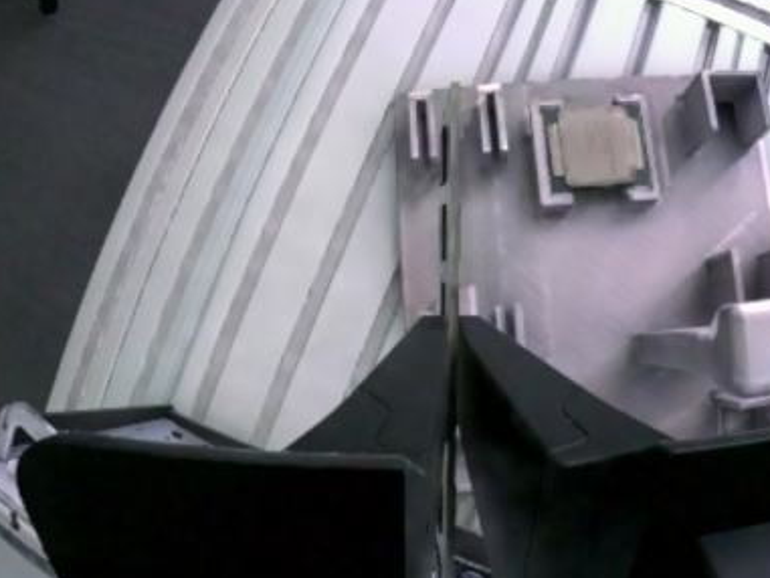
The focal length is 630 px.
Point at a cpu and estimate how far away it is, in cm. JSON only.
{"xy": [617, 158], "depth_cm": 31.6}
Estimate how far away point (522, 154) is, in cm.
33.6
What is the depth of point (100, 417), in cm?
24.1
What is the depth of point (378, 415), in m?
0.067
